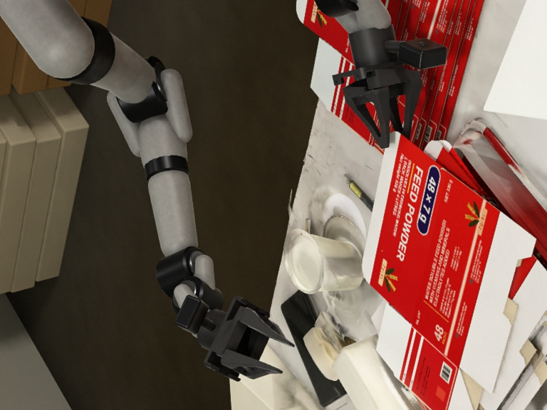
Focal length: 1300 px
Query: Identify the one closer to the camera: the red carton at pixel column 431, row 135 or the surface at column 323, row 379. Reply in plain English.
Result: The red carton at pixel column 431, row 135 sits closer.
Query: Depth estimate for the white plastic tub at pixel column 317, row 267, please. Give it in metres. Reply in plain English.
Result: 1.84 m from the camera.
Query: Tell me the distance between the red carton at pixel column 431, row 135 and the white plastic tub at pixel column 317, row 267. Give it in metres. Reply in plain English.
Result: Looks like 0.28 m.
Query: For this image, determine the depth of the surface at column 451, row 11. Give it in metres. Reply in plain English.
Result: The surface at column 451, row 11 sits about 1.58 m away.
